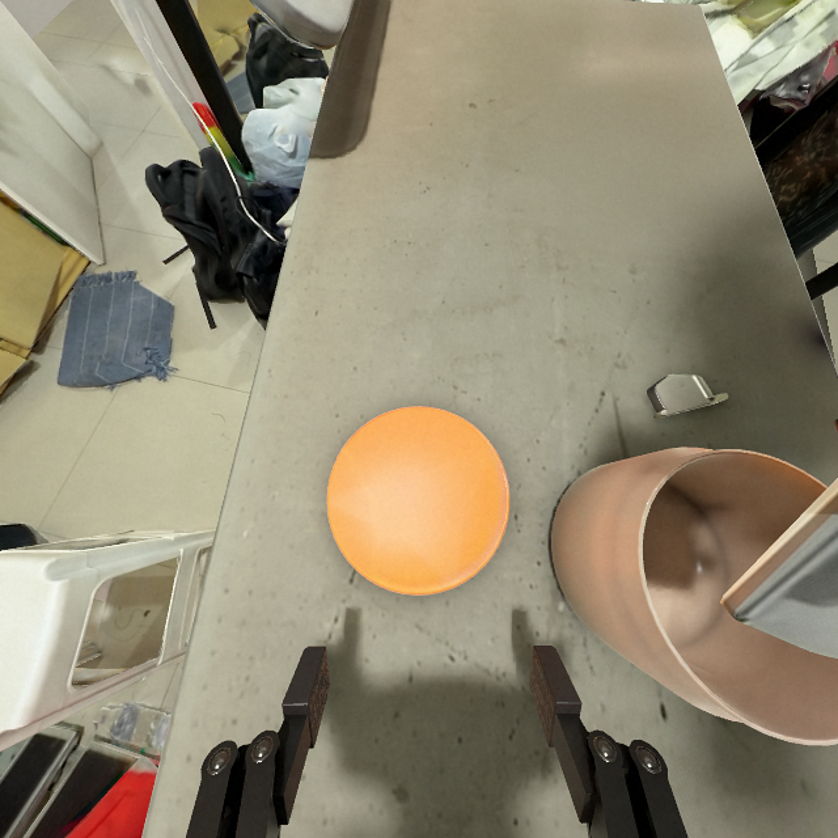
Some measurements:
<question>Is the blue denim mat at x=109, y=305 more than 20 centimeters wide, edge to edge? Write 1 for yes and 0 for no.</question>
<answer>1</answer>
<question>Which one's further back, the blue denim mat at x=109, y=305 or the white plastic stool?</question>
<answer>the blue denim mat</answer>
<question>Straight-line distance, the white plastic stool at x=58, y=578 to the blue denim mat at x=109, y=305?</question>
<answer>114.4 centimeters</answer>
